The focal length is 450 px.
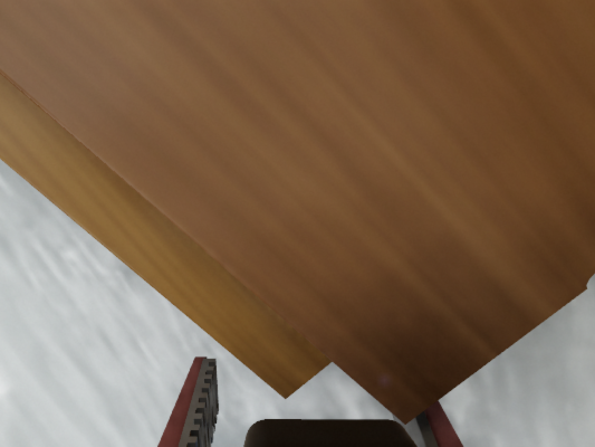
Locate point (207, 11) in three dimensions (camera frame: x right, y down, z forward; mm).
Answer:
(-17, -39, 83)

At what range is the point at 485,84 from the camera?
0.088 m

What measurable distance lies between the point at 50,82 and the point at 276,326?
0.278 feet

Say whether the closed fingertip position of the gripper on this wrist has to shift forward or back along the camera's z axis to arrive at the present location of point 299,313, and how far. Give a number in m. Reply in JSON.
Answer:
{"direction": "back", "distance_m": 0.043}

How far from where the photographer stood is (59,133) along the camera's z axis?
0.373 feet

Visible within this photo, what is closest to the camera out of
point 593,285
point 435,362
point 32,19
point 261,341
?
point 32,19

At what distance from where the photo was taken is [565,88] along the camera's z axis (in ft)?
0.289

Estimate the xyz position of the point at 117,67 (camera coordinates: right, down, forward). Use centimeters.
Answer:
(-3.4, -3.0, 8.6)

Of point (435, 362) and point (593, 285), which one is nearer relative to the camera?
point (435, 362)

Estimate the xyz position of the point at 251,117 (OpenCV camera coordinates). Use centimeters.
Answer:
(-0.9, -2.1, 8.9)

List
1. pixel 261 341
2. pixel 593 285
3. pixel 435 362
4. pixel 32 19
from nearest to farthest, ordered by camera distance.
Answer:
pixel 32 19
pixel 435 362
pixel 261 341
pixel 593 285

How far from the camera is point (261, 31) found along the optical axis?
8.4 cm

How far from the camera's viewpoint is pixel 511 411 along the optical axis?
174 millimetres

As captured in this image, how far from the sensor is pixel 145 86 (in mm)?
87

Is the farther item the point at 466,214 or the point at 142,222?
the point at 142,222

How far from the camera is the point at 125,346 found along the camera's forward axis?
0.536ft

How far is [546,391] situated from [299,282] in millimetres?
126

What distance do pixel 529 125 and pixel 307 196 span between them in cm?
4.6

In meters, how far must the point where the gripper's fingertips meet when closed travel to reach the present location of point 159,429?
0.070

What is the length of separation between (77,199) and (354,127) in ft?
0.252

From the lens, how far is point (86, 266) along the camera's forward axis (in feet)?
0.502

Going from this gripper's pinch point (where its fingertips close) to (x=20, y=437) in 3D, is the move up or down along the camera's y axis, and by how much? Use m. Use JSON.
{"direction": "down", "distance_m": 0.033}

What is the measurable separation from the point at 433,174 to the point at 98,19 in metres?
0.071

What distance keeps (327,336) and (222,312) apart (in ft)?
0.126

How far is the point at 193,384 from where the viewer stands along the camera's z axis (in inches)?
5.12

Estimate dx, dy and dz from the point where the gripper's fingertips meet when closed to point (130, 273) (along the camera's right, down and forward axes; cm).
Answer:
(-6.0, -3.5, 0.7)

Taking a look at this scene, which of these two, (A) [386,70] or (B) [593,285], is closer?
(A) [386,70]
